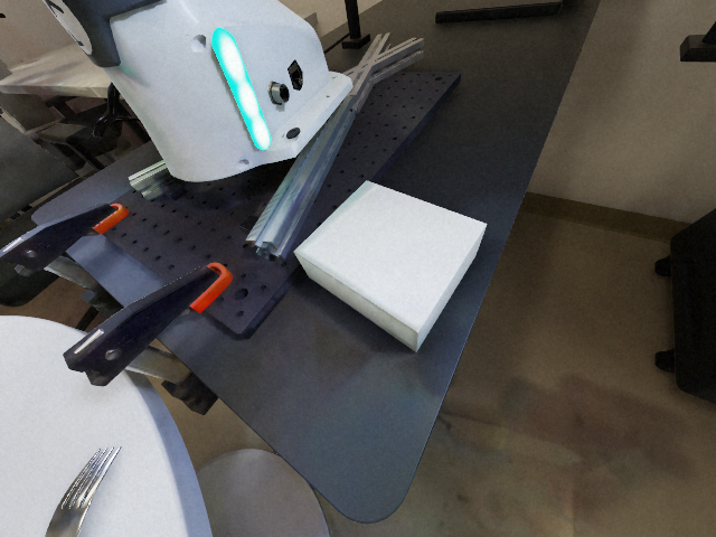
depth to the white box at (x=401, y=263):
16 centimetres
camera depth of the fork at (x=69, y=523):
17 centimetres
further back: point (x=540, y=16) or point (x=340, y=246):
Point (x=540, y=16)
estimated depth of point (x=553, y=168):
101 centimetres
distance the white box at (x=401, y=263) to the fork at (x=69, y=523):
28 centimetres
